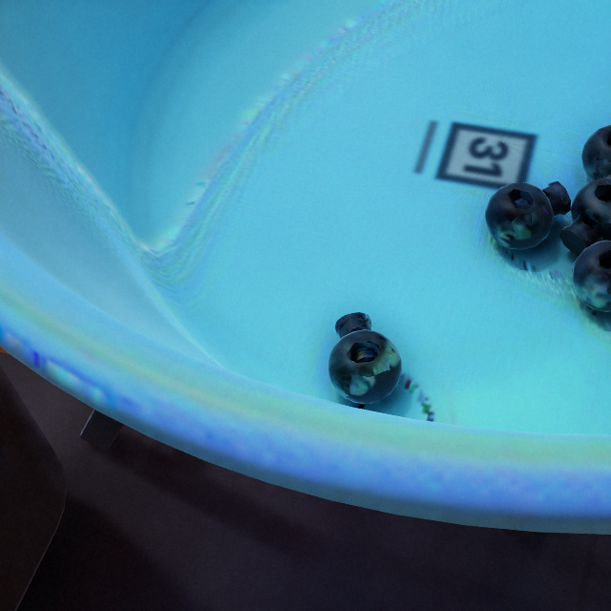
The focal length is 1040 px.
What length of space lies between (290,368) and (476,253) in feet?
0.200

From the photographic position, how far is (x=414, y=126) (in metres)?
0.311

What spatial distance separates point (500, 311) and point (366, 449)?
0.424 ft

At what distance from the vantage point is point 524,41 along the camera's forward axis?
328mm

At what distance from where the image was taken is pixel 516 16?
335 millimetres

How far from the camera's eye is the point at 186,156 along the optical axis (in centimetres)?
31.2

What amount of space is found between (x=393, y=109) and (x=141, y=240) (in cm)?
8.8

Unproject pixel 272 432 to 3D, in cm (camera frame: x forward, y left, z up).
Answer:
(15.3, 0.5, -1.9)

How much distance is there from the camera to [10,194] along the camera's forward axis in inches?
8.70

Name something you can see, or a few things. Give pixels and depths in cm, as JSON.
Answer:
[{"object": "black hollow ball", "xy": [355, 333], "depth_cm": 25.3}]

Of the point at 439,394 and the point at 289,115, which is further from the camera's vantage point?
the point at 289,115

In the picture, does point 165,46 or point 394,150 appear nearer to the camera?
point 394,150

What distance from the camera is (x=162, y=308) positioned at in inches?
10.15

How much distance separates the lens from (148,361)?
0.530 feet

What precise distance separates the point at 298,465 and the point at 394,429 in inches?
0.59

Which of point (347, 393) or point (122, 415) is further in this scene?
point (347, 393)

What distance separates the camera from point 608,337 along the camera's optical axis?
26.3cm

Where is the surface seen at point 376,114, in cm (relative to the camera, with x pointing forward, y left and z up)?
(31.5, -2.2, 5.8)
